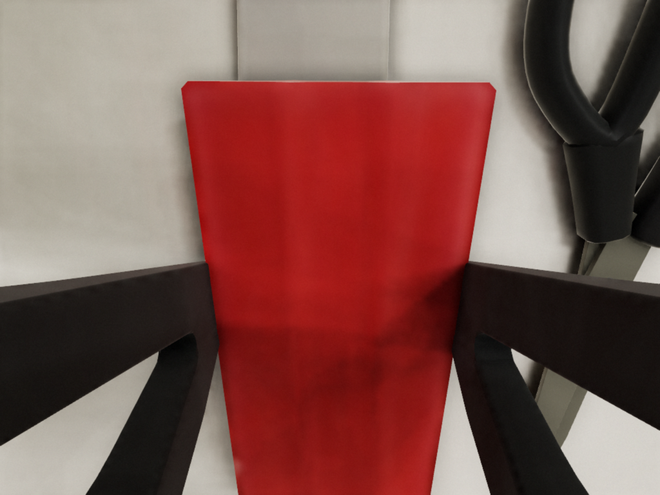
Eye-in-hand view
<question>From the camera's point of view, is the spot at <457, 445> more than 6 cm away? Reply YES or NO.</question>
<answer>YES</answer>
<question>the depth at the red handled scraper at <310, 325> in centimeters?</question>
<answer>7.3 cm</answer>
<question>Give me the range from the camera to the spot at <288, 365>. Give it in centimeters.</question>
<answer>7.7 cm</answer>
<question>Please report the distance between the lens and the spot at <541, 31>. Give it in centimeters.</question>
<answer>6.2 cm</answer>
<question>camera to the spot at <422, 167> distance pls
Give it in centimeters.</question>
<answer>6.1 cm</answer>
